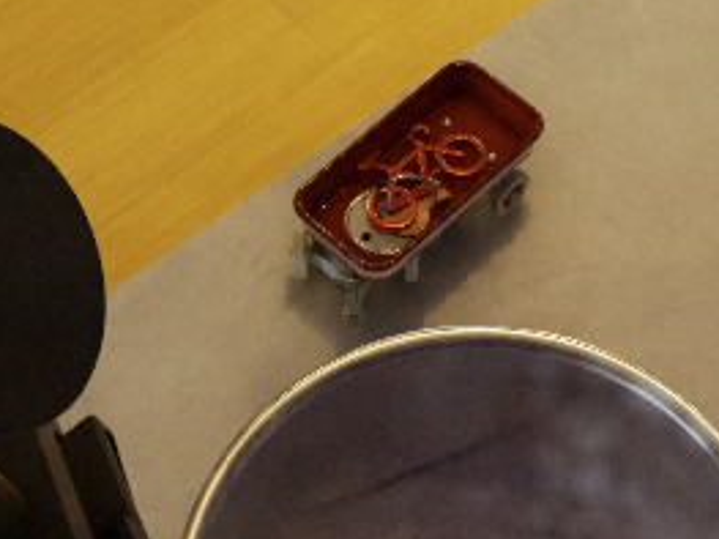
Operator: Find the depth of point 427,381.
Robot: I'd say 61.9 cm.
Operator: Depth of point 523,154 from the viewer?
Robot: Roughly 69.7 cm from the viewpoint.
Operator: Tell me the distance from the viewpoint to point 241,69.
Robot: Close to 172.4 cm.
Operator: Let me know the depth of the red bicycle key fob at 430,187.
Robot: That's 68.6 cm.
